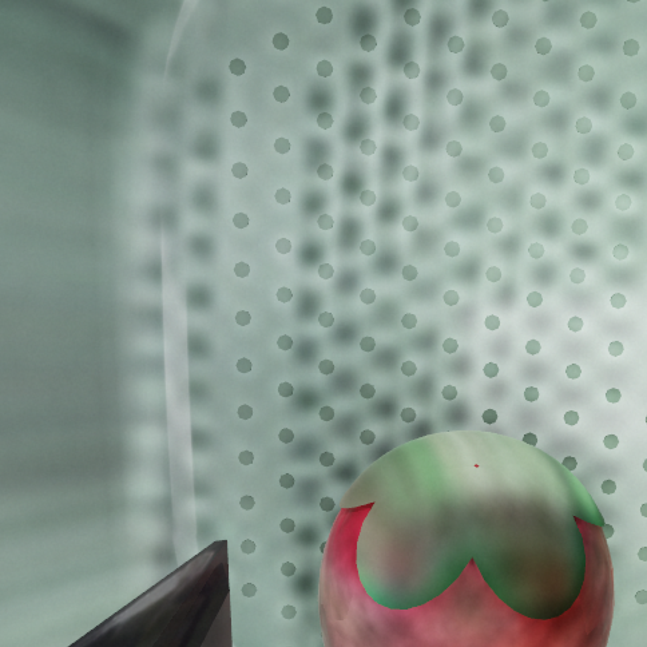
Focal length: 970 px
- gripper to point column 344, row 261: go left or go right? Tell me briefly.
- Point column 344, row 261 lies to the gripper's left.
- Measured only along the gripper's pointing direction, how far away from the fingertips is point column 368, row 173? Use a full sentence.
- For the fingertips to be even with point column 368, row 173, the arm must advance 1.7 cm.
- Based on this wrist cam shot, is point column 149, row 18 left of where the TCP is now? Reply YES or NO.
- YES
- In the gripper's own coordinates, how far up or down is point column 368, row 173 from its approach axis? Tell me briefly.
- It's 7.0 cm up in the gripper's frame.
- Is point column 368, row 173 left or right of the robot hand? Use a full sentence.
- In the photo, point column 368, row 173 is found to the left of the gripper.
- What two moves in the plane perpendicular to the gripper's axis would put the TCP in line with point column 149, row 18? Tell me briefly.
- It's 5.3 cm left and 9.6 cm up.
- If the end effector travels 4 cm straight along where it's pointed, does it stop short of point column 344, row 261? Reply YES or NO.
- NO
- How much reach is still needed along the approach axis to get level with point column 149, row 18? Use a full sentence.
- The gripper's remaining advance to be level with point column 149, row 18 is 1.3 cm.
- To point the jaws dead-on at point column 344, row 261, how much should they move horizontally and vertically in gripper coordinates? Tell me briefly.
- Go 2.1 cm left and 5.4 cm up.
